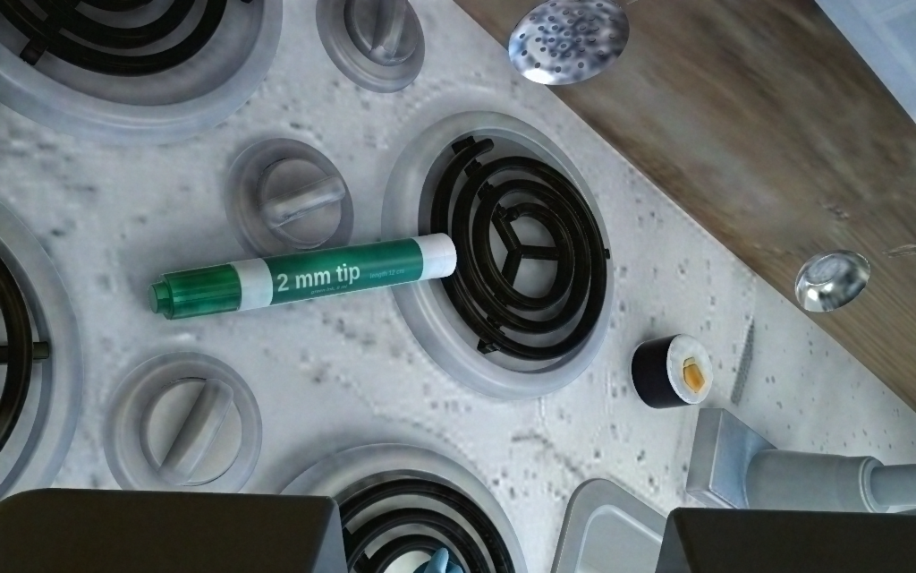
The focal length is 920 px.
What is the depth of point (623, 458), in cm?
44.6
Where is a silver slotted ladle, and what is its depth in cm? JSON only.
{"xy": [594, 59], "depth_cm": 39.0}
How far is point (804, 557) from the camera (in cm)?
4.7
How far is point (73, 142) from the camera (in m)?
0.306
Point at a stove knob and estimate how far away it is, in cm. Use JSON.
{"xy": [190, 445], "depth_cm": 29.0}
